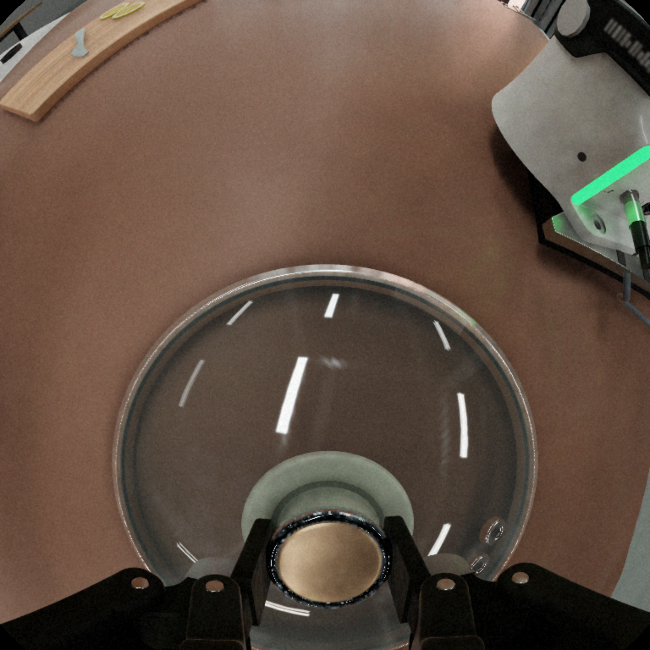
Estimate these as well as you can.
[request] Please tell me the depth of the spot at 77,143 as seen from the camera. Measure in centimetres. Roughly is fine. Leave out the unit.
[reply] 18
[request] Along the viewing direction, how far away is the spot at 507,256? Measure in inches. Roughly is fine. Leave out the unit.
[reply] 7
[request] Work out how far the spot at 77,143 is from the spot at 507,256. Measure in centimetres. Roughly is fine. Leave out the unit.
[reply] 38
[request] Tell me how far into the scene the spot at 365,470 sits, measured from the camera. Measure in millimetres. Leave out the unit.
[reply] 105
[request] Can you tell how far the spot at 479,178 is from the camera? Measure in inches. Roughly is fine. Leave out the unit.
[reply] 8
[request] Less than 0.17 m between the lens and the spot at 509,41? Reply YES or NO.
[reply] NO.
